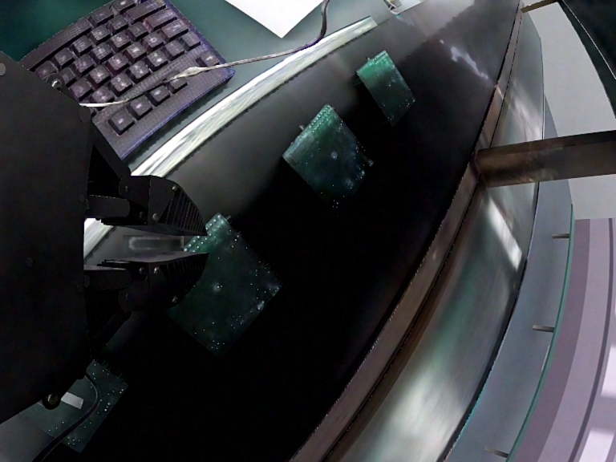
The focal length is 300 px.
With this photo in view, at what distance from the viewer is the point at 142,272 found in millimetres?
112

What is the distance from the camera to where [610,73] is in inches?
16.87

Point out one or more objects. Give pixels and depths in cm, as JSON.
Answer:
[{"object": "green circuit board", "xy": [338, 168], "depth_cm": 32.1}, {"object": "thin rectangular strip", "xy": [135, 241], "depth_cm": 16.5}, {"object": "thin cable", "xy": [191, 73], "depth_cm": 14.1}]

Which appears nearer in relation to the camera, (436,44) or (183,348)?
(183,348)

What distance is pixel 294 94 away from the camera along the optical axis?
1.049 ft

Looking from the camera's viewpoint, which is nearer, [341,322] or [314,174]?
[314,174]

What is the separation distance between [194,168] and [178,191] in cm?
12.3

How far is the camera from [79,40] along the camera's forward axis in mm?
166

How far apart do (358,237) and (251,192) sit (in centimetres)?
14.7

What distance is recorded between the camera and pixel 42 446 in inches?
5.94

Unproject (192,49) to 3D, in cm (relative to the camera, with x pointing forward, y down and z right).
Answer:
(22.7, -16.4, -10.5)

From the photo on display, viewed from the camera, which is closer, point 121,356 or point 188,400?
point 121,356

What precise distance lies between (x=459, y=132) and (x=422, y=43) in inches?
7.64

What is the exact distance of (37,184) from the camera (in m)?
0.051

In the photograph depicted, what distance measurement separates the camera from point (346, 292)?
353 millimetres

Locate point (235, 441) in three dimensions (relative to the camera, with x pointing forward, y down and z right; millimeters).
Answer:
(264, 226, -78)

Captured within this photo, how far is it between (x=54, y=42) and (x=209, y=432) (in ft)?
1.278

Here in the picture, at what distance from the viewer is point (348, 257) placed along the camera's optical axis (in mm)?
356
